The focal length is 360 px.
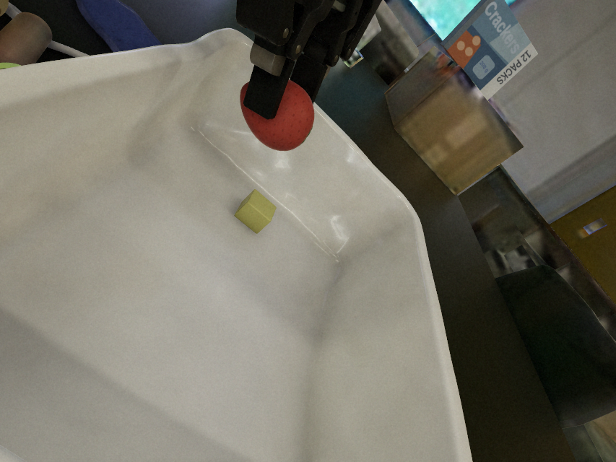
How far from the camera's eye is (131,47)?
1.183 ft

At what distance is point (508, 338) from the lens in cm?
77.4

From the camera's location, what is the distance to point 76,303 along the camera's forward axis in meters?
0.194

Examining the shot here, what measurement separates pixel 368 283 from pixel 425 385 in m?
0.125

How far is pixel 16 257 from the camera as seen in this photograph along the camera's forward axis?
18.8 cm

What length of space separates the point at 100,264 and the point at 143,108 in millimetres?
101

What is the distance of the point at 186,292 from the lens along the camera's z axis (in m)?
0.249

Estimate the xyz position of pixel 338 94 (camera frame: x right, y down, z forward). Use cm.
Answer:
(8.3, -37.1, 99.2)

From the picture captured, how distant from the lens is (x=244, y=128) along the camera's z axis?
0.375 metres

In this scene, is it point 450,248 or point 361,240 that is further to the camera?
point 450,248

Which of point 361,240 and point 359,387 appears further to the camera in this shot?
point 361,240

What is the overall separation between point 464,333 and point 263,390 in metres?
0.462

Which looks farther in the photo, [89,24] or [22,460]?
[89,24]

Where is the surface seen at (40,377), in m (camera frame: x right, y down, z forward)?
(-0.120, 0.066, 0.165)

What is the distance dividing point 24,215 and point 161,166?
12.6 centimetres

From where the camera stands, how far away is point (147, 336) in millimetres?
211

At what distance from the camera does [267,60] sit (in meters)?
0.202
